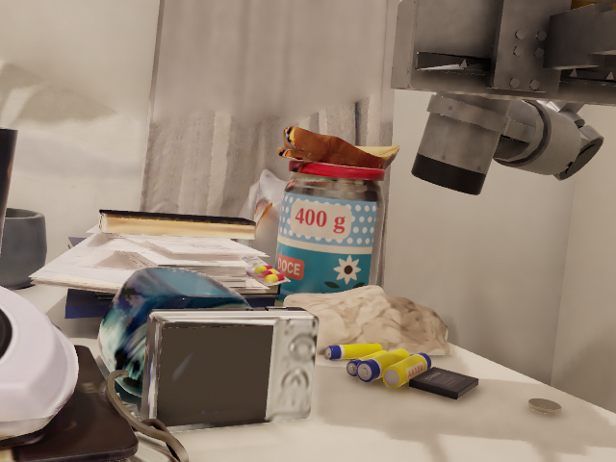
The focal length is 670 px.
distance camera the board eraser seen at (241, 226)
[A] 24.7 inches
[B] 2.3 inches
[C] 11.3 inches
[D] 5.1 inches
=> A
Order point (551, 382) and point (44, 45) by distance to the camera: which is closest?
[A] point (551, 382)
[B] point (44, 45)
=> B
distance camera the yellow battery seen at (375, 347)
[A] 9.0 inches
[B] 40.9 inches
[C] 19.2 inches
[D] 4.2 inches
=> C
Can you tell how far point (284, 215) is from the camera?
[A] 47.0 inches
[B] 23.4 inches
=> B
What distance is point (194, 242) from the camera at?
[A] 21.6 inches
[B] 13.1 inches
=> A
